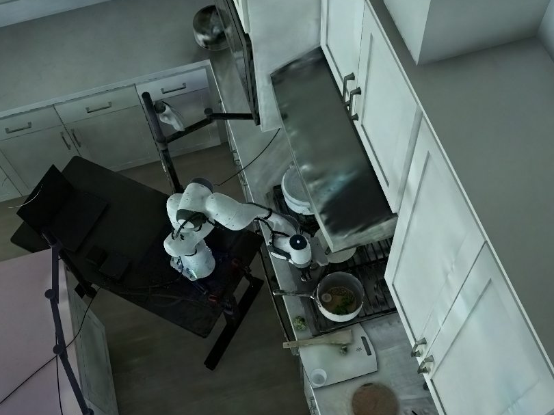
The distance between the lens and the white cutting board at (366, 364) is 2.77 metres.
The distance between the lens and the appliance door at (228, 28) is 2.78 metres.
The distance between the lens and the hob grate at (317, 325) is 2.84 metres.
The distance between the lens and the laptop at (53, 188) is 3.38 metres.
